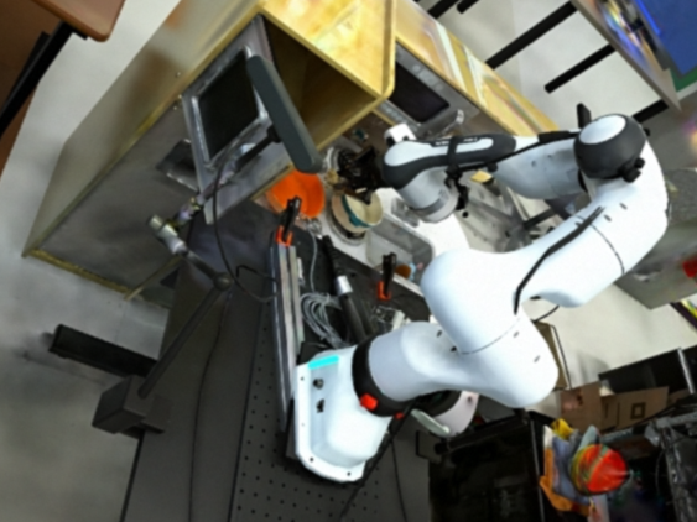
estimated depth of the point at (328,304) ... 1.3 m
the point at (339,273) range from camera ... 1.3 m
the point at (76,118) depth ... 2.0 m
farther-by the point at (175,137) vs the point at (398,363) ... 0.3 m
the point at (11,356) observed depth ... 1.6 m
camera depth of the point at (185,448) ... 1.0 m
